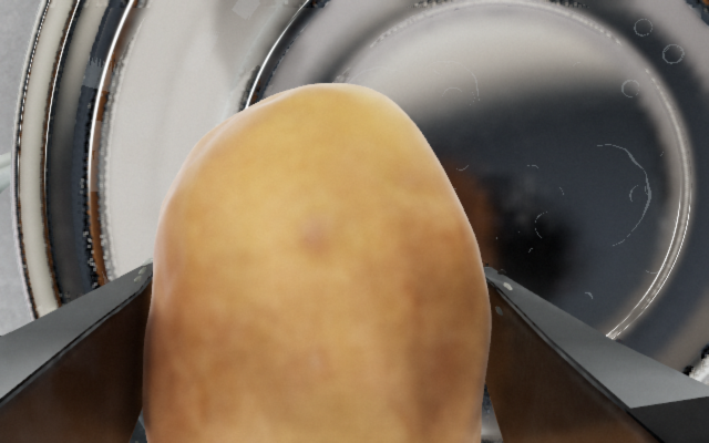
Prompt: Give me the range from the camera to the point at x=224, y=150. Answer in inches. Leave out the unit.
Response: 4.3

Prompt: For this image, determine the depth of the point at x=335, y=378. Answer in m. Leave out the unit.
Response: 0.099

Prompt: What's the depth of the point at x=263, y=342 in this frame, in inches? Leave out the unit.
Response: 3.9

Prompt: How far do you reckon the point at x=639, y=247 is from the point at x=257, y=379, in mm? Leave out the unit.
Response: 167

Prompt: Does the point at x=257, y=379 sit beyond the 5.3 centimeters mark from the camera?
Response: Yes.

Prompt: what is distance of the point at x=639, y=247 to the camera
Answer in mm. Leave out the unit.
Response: 226

